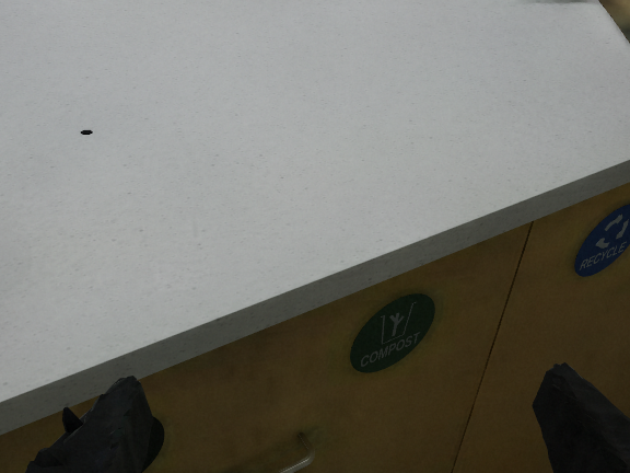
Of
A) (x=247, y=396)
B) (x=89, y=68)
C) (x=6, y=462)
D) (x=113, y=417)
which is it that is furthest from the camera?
(x=89, y=68)

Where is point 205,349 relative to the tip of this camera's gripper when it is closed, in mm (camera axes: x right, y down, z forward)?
(-88, 63, 486)

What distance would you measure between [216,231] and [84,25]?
392 millimetres

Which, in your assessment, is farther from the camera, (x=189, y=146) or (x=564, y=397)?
(x=189, y=146)

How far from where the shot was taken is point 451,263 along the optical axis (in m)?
0.78

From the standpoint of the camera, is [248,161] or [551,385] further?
[248,161]

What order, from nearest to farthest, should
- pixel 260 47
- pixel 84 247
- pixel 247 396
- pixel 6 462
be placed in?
pixel 6 462 < pixel 84 247 < pixel 247 396 < pixel 260 47

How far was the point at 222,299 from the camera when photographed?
0.61m

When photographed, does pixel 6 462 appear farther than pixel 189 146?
No

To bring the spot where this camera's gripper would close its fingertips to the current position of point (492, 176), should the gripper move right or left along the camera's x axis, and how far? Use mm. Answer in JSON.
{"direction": "right", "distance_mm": 160}

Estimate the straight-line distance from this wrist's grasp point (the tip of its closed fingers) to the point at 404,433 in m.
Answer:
0.86

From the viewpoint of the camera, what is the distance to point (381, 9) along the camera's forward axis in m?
1.01

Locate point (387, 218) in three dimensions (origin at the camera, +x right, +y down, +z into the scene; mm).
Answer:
(63, -16, 702)

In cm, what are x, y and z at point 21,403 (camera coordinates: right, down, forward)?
(-19.7, 11.2, 54.0)

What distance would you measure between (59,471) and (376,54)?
0.86 m

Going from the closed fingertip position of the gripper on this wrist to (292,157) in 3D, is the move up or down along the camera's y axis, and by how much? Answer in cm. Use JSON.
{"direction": "up", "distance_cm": 9.7}

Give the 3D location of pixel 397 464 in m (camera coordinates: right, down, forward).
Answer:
(0.101, 0.279, 0.997)

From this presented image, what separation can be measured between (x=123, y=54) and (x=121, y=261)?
0.33 meters

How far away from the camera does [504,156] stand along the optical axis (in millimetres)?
786

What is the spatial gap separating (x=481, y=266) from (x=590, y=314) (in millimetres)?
292

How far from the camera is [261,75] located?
0.87m

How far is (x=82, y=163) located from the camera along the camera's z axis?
0.73m

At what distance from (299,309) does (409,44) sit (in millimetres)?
426

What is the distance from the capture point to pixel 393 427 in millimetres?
928

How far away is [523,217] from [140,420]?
67.0 centimetres

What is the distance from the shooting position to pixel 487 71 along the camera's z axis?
0.91m

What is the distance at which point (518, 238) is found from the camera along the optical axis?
2.700 ft
